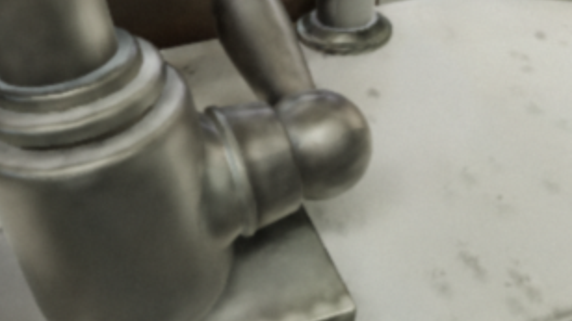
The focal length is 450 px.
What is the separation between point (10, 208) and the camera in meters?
0.064

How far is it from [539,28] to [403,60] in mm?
71

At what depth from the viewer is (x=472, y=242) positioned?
0.137 m

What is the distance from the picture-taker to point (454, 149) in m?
0.165

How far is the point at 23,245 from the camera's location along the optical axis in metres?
0.070

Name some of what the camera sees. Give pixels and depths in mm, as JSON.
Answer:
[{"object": "tap lever", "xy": [288, 151], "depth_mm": 89}]

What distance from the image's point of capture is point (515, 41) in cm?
21.7

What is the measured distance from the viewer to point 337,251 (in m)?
0.133

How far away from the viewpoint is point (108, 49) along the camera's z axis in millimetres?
64

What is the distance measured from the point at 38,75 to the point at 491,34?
0.213 meters

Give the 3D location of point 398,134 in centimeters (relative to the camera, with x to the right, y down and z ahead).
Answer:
(3.9, -1.0, 17.0)

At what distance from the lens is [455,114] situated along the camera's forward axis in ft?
0.587

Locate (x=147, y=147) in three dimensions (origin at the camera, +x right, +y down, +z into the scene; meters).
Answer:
(-0.021, -0.002, 0.064)

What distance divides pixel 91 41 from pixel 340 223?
0.320 feet
